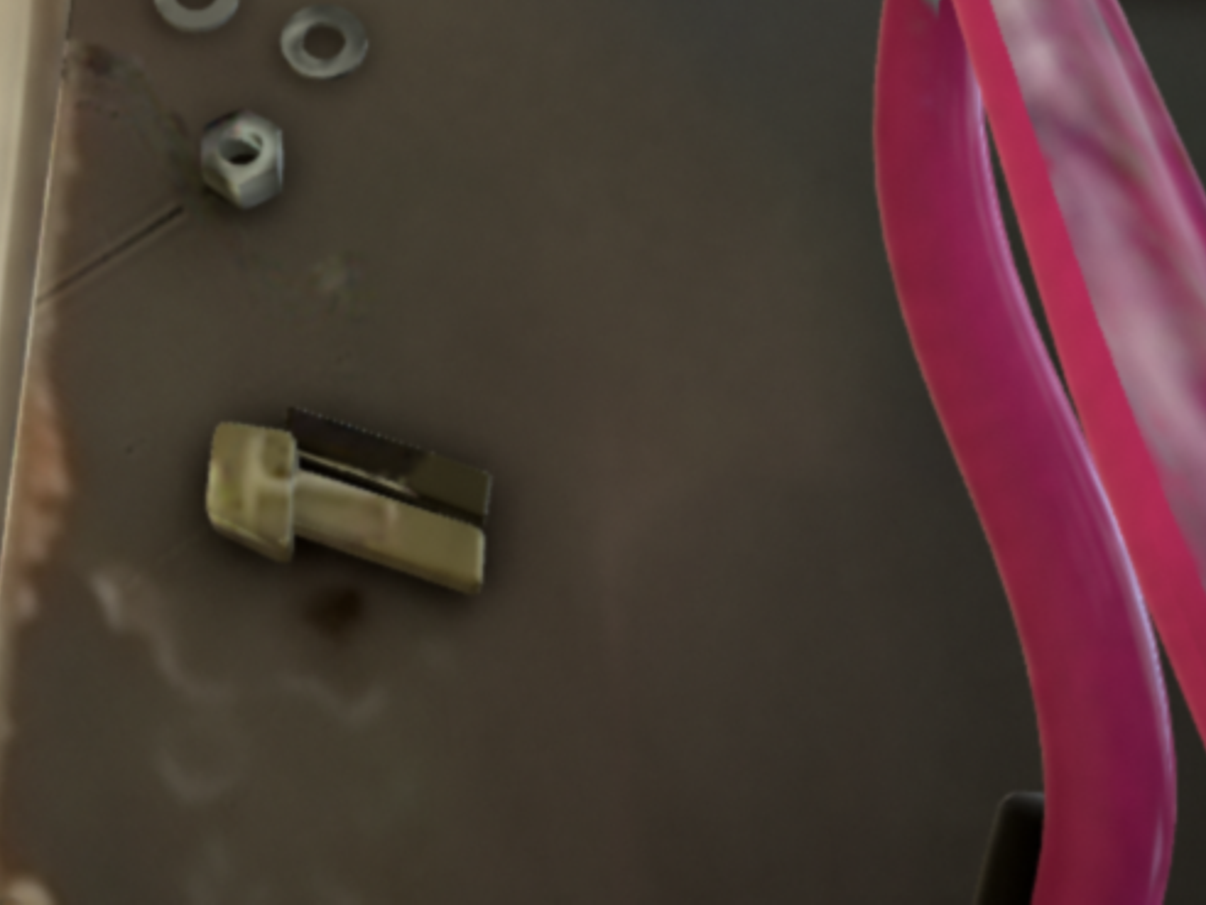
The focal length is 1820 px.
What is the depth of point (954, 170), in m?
0.246
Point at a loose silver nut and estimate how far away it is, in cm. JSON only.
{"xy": [246, 128], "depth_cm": 46.7}
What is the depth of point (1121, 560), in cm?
22.7
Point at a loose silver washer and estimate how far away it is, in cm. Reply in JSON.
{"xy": [354, 47], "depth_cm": 49.1}
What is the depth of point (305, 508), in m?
0.431
